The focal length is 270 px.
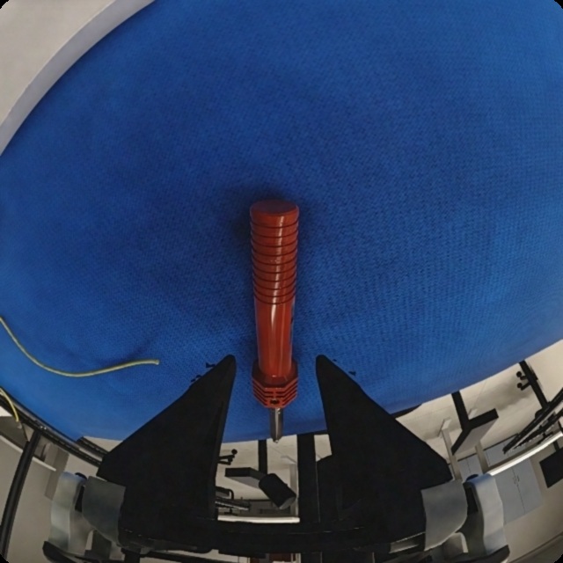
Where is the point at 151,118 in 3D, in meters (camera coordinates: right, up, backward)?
(-0.046, 0.058, -0.076)

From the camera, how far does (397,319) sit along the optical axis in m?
0.14

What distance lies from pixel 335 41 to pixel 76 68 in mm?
96

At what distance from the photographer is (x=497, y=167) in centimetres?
8.4

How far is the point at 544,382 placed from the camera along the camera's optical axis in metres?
0.68

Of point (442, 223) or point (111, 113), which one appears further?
point (442, 223)

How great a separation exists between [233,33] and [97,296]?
141 millimetres

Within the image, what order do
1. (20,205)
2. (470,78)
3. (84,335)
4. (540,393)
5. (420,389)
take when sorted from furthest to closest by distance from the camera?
1. (540,393)
2. (420,389)
3. (84,335)
4. (20,205)
5. (470,78)

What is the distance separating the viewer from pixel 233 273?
0.12m

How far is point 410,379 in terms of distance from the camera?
177mm

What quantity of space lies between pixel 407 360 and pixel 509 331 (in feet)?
0.29

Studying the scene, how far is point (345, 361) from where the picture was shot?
0.16m

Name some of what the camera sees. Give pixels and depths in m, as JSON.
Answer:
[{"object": "red soldering iron", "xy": [268, 253], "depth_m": 0.092}, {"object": "yellow wire", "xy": [90, 373], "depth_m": 0.161}]

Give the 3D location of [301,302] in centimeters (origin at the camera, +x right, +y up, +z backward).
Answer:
(0.9, -1.0, -12.8)

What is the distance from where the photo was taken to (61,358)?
0.556ft

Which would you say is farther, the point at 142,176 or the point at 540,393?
the point at 540,393

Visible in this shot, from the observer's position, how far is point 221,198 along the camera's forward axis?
0.318 feet

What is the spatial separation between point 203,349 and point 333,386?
8.3 centimetres
